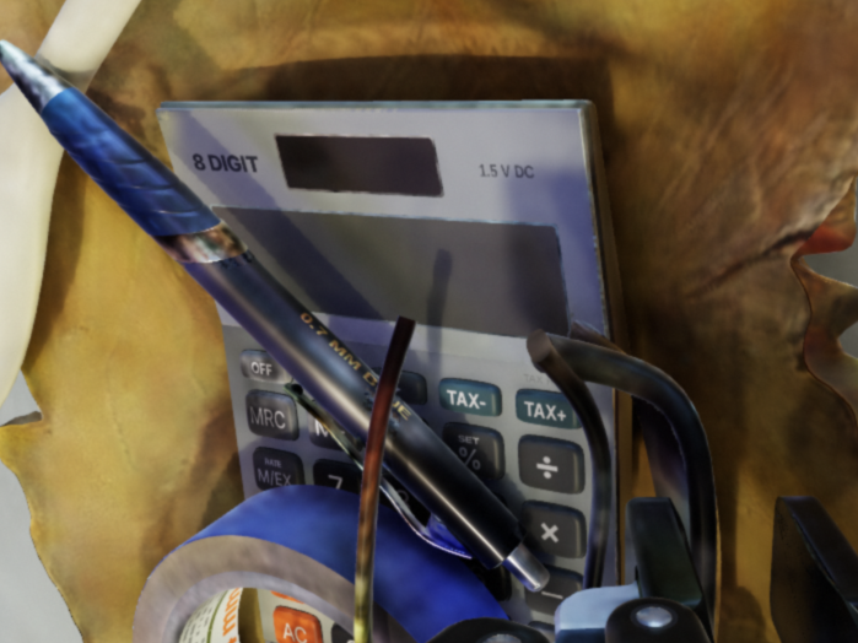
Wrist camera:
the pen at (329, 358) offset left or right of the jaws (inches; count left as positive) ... 3
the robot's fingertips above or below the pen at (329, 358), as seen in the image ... below
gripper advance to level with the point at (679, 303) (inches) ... 1
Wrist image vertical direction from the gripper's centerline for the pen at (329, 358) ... up
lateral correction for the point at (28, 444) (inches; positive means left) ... 6
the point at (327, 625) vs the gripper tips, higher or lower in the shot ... lower
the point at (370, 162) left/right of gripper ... left
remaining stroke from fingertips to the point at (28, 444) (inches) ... 3
